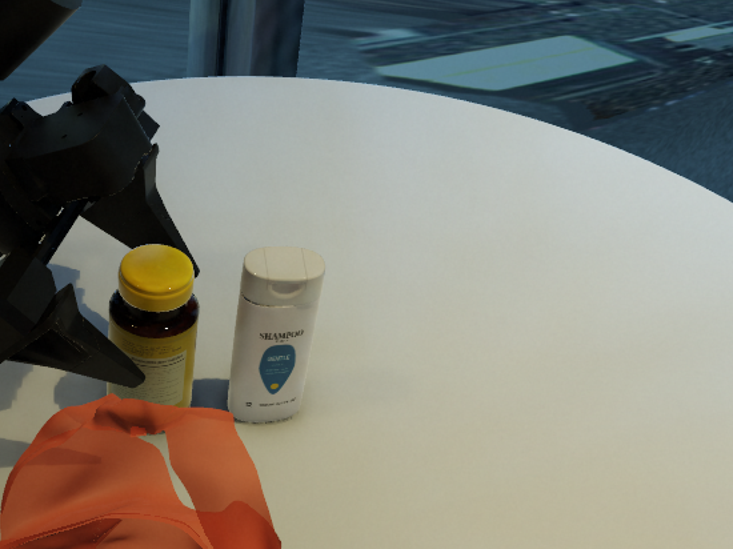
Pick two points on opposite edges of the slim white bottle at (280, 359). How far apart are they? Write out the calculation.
Physical size ~ 4.6 cm
Edges: (231, 354), (309, 363)
Size in the image = sqrt((309 - 231)**2 + (363 - 354)**2) = 79 px
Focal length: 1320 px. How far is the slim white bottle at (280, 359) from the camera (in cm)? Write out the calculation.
Depth = focal length * physical size / size in the image = 1320 * 4.6 / 79 = 76.9 cm
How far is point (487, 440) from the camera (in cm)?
82.1
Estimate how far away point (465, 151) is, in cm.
104.8
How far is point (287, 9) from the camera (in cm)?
162.5
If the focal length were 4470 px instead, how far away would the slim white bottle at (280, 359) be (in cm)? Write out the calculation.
Depth = focal length * physical size / size in the image = 4470 * 4.6 / 79 = 260.3 cm
